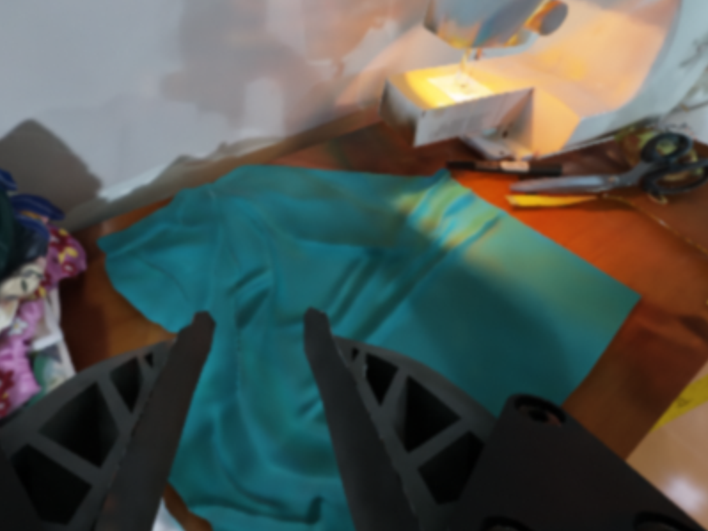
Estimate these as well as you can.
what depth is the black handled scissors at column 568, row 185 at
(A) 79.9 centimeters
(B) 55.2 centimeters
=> (B) 55.2 centimeters
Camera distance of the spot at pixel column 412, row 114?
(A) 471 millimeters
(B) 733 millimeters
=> (A) 471 millimeters
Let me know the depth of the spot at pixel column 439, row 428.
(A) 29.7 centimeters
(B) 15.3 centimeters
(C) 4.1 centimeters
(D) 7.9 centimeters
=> (D) 7.9 centimeters
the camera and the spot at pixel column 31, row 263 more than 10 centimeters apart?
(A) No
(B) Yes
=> (B) Yes
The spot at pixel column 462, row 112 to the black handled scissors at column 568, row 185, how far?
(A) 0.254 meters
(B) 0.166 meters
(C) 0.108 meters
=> (B) 0.166 meters
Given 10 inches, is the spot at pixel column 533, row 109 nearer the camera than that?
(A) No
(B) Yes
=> (A) No
